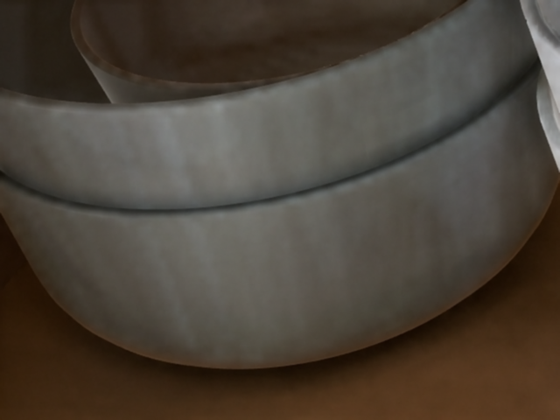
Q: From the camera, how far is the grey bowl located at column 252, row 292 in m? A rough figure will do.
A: 0.59 m
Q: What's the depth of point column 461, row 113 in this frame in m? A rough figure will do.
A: 0.58 m
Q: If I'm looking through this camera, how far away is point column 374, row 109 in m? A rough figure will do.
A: 0.56 m
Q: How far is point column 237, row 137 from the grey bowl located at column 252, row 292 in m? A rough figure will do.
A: 0.05 m
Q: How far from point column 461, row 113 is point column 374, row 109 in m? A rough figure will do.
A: 0.03 m
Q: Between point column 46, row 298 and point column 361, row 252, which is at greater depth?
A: point column 46, row 298
